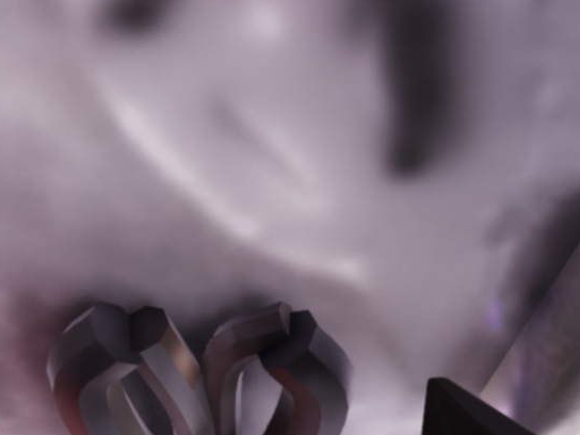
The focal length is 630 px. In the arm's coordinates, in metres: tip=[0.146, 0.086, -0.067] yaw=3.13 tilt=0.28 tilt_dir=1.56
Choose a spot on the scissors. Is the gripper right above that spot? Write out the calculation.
Scissors: at (275, 338)
Going straight down, the gripper lands at: (207, 312)
Error right in the picture ≈ 0.013 m
Error up in the picture ≈ 0.005 m (measured in the arm's xy plane; from this camera angle, the point appears below the landing spot)
Picture right, in the arm's axes = (cos(yaw), sin(yaw)) = (cos(3.13), sin(3.13)) = (-1.000, 0.012)
Picture up, in the arm's axes = (-sin(yaw), cos(yaw)) = (-0.012, -1.000)
Move = error right × picture right + error up × picture up = 0.013 × (-1.000, 0.012) + 0.005 × (-0.012, -1.000) = (-0.013, -0.005) m
New position = tip + move = (0.146, 0.086) + (-0.013, -0.005) = (0.133, 0.081) m
Length of the move = √((-0.013)² + (-0.005)²) = 0.014 m
Lined up (within 0.02 m)? 0.014 < 0.02, so yes
